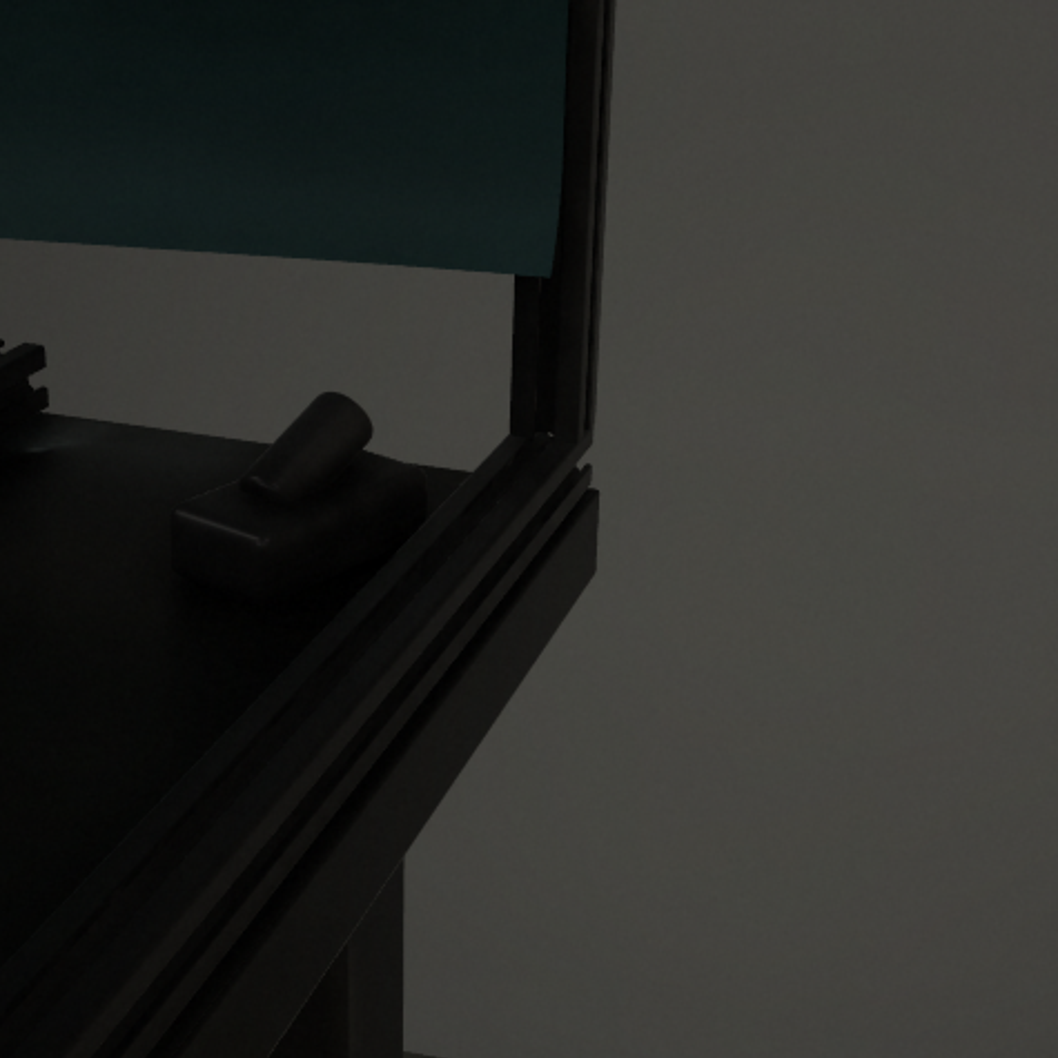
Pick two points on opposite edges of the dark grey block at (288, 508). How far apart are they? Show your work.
Actual size ≈ 3.4 cm
Endpoints: (254, 463), (338, 573)
Size in pixels = √((338 - 254)² + (573 - 463)²) = 138 px
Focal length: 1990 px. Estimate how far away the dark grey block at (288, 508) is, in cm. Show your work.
Distance = focal length · actual size / size in pixels = 1990 · 3.4 / 138 = 49.0 cm
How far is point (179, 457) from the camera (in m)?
0.573
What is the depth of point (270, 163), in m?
0.521
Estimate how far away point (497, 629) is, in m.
0.488
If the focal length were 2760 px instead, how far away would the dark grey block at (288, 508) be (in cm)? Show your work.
Distance = focal length · actual size / size in pixels = 2760 · 3.4 / 138 = 68.0 cm
